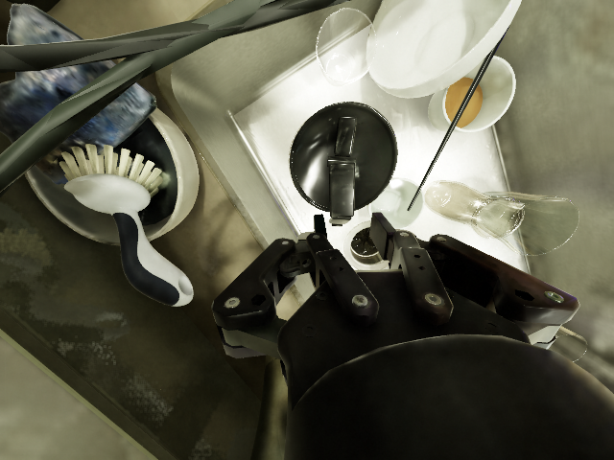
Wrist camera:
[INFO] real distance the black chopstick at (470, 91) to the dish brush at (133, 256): 16.5 inches
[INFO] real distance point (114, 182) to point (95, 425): 7.8 inches
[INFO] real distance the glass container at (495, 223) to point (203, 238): 14.3 inches
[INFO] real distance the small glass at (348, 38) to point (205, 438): 20.5 inches
